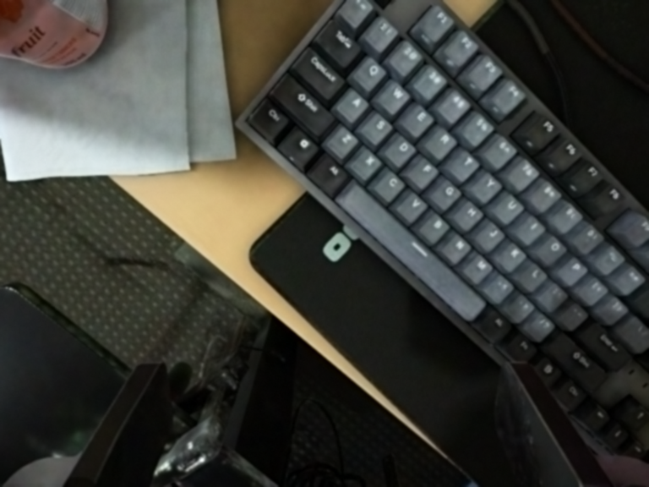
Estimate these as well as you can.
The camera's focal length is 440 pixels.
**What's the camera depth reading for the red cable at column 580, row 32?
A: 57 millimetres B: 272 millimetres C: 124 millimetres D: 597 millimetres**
B

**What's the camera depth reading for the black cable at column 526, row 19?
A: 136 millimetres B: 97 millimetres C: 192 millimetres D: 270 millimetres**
D

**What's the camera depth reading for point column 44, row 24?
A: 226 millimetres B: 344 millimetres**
A

